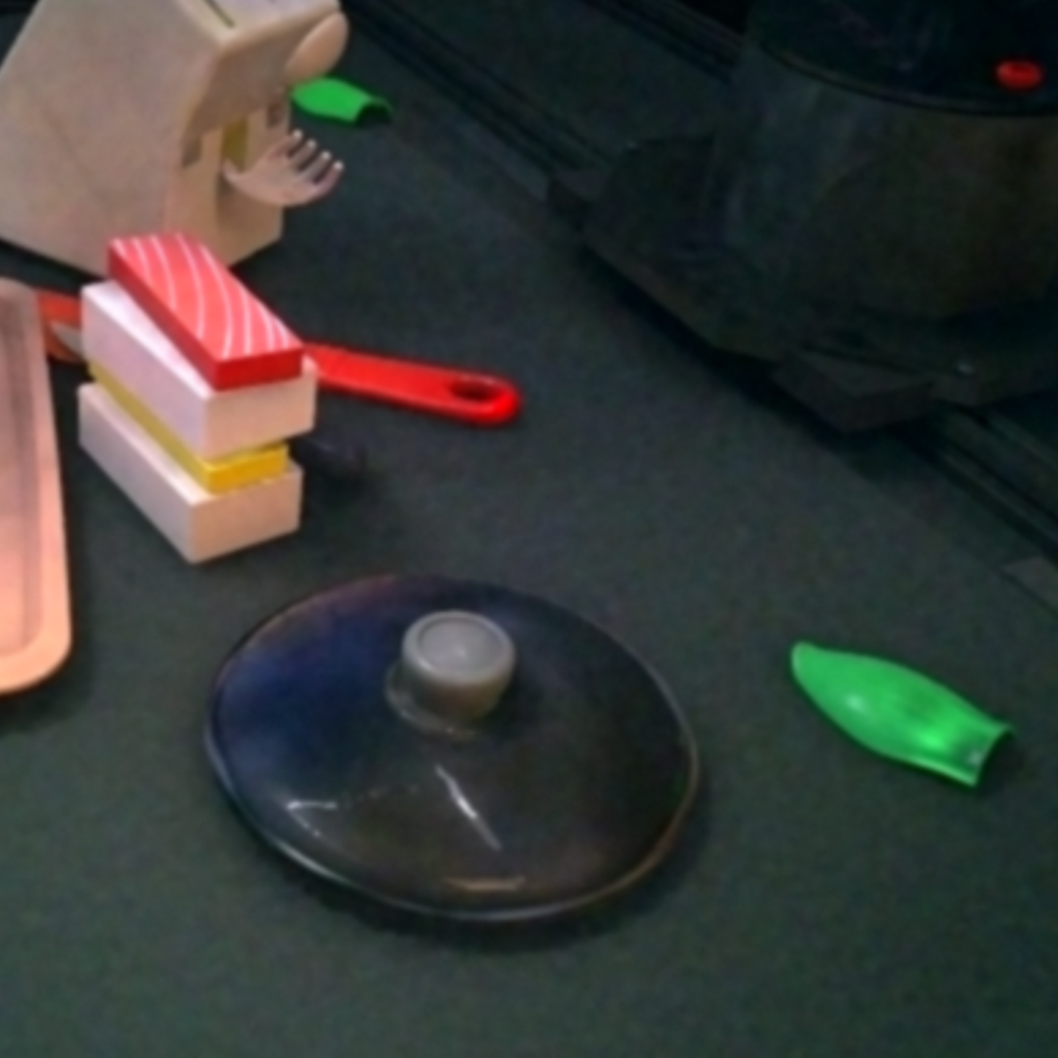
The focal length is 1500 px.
**Before I do anything, I need to know how wide the black pot lid is.**
4.6 inches

**How far back from the lens is the striped toy food block at (191, 300)?**
16.2 inches

**Can you measure the black pot lid at (564, 779) to the striped toy food block at (191, 300)?**
6.6 inches

**The green vegetable at (898, 711) length?**
2.2 inches

